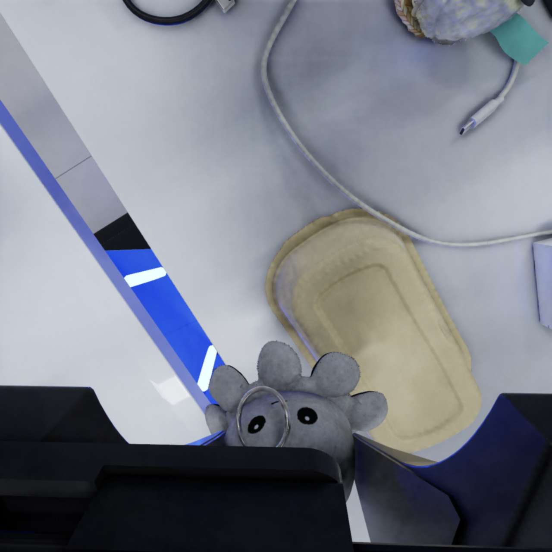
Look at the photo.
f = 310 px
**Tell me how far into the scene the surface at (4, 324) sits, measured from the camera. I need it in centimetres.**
25.0 cm

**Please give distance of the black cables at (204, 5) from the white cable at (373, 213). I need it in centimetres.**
16.5 cm

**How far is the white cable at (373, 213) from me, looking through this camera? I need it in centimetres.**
20.5 cm

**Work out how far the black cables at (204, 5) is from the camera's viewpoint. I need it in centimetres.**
19.2 cm

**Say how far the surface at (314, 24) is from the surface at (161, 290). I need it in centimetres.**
53.4 cm

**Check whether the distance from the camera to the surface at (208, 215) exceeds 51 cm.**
no

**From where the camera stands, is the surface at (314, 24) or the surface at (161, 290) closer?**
the surface at (314, 24)

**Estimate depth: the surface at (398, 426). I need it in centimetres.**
21.4 cm

